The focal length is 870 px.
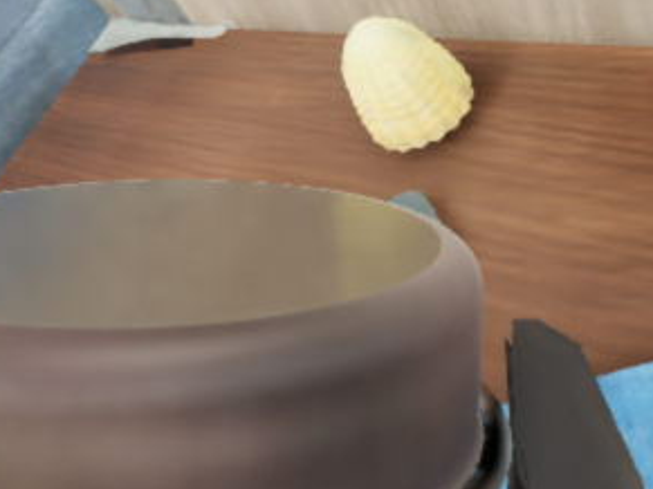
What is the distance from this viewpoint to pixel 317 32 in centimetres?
34.8

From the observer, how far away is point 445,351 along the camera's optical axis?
0.104m

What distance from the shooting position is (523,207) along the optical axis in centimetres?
24.0

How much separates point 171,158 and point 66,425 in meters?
0.275

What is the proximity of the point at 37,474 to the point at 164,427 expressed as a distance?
0.013 meters

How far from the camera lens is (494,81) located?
0.903ft

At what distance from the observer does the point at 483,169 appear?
257mm

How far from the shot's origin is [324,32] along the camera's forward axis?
34.5 cm

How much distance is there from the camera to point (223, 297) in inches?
3.93

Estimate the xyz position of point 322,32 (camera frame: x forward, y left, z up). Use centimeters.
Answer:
(34.6, 0.0, 8.2)

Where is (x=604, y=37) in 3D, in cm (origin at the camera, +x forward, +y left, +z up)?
(25.4, -8.3, 6.3)

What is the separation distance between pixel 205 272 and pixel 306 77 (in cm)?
23.5

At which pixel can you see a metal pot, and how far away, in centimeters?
[10, 393], 8.6 centimeters

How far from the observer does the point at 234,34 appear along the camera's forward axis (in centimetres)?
38.1
